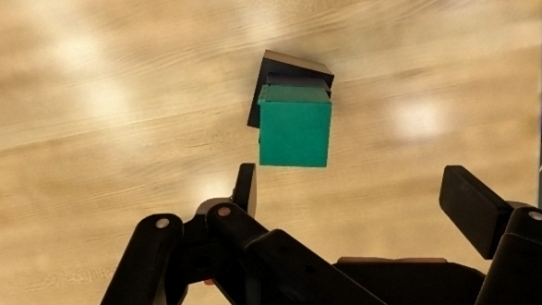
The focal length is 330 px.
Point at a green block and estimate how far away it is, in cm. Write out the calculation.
Position in the image: (285, 143)
Endpoints: (260, 124), (329, 127)
Size in the image = √((329 − 260)² + (127 − 124)²) = 69 px
Real size ≈ 4.3 cm
Depth = focal length × real size ÷ size in the image = 330 × 4.3 ÷ 69 = 20.6 cm
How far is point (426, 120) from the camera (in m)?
0.37
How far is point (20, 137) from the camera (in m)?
0.39
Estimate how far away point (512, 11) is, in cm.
33.6
